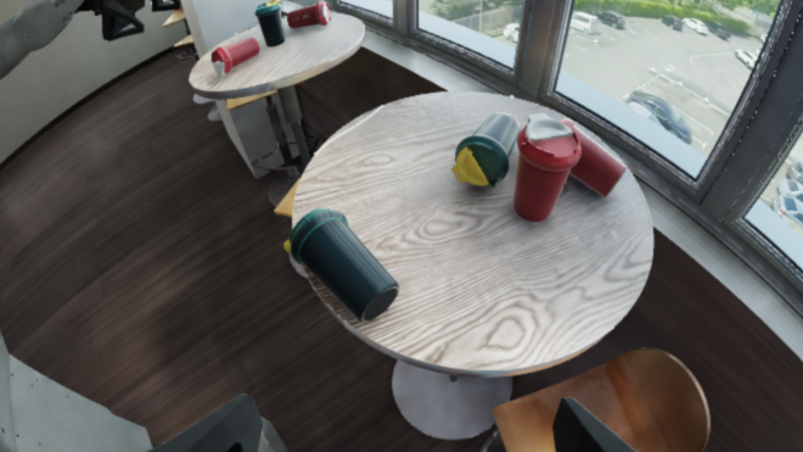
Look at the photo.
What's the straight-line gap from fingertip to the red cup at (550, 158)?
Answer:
0.400 metres
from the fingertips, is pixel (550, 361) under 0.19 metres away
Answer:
no
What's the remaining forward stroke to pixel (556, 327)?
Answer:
0.291 metres
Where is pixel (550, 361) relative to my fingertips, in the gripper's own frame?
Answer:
right 0.147 metres / down 0.217 metres / forward 0.252 metres
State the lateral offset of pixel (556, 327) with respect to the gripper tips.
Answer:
right 0.161 metres
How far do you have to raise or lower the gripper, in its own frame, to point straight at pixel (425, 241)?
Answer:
down 0.132 metres
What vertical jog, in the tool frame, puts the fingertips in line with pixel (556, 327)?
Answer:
down 0.196 metres
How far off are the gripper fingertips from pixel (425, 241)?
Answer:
0.428 metres
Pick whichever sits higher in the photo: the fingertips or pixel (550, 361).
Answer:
pixel (550, 361)
